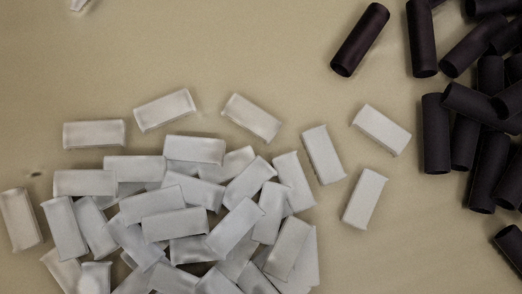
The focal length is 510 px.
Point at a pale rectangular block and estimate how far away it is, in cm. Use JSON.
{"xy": [333, 170], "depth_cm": 12.9}
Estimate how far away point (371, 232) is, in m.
0.130
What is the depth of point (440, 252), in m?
0.130
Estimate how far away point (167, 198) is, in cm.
12.0
